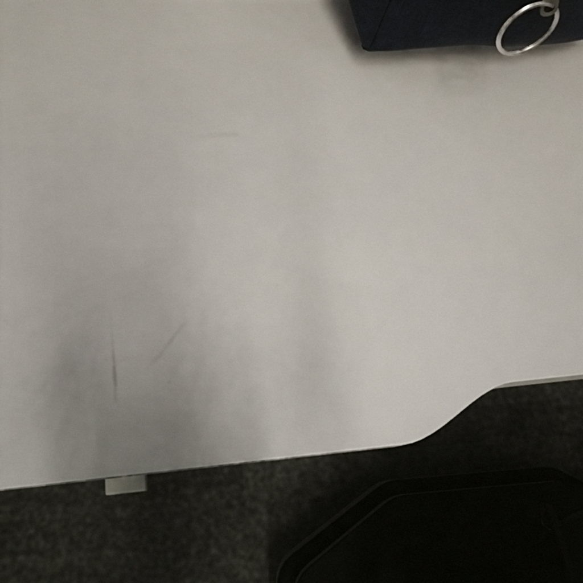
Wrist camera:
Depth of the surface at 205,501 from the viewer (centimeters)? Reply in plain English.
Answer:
The camera is 97.9 cm from the surface at 205,501.
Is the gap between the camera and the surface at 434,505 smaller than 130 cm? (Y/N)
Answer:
Y
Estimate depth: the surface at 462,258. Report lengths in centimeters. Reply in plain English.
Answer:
About 35.3 cm from the camera.
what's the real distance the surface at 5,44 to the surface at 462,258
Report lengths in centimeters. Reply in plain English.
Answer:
Just about 28.0 cm.
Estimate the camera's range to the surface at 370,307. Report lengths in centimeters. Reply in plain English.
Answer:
Somewhere near 34.3 cm.
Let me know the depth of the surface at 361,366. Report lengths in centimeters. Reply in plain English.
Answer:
Depth: 33.5 cm.
